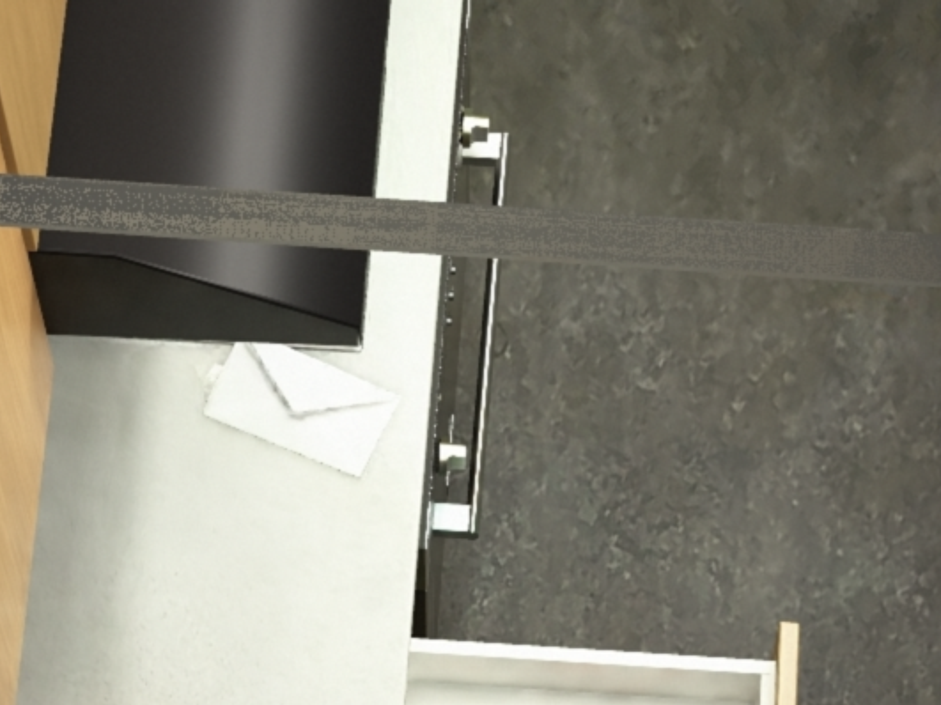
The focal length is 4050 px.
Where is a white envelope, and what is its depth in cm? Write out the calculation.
Position in the image: (284, 390)
Opposite edges: (213, 367), (380, 437)
Span in the image = sqrt((380 - 213)**2 + (437 - 367)**2) = 181 px
Real span ~ 17.3 cm
Distance = focal length * real span / span in the image = 4050 * 17.3 / 181 = 387.1 cm
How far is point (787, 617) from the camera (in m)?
4.635
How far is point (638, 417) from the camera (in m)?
4.726
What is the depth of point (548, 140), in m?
4.859
